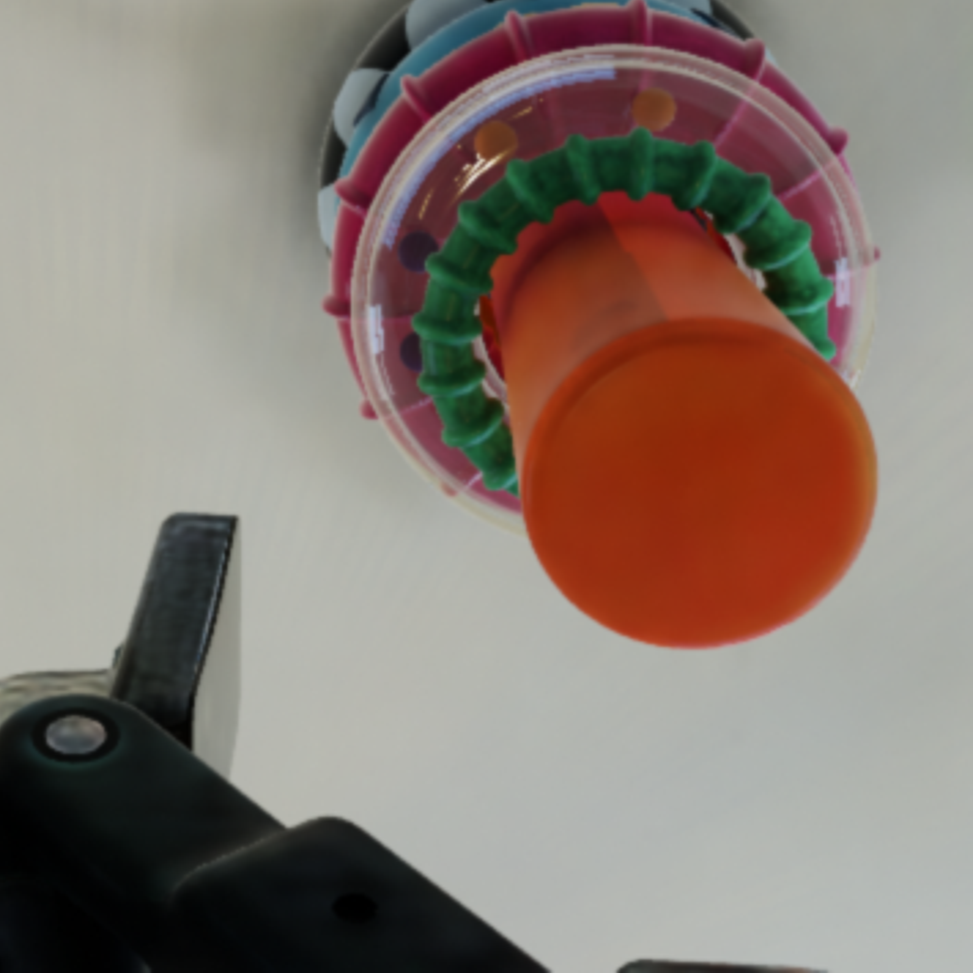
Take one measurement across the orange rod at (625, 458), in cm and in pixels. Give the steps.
Physical size ≈ 4.0 cm
Opposite edges: (531, 546), (783, 312)
Apparent size = sqrt((783 - 531)^2 + (546 - 312)^2) = 344 px
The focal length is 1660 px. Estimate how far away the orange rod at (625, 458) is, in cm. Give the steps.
Depth = focal length * physical size / apparent size = 1660 * 4.0 / 344 = 19.3 cm
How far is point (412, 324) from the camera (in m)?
0.253
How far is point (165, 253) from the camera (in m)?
0.385
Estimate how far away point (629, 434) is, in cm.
18.7
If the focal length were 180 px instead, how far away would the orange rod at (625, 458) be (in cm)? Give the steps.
Depth = focal length * physical size / apparent size = 180 * 4.0 / 344 = 2.1 cm
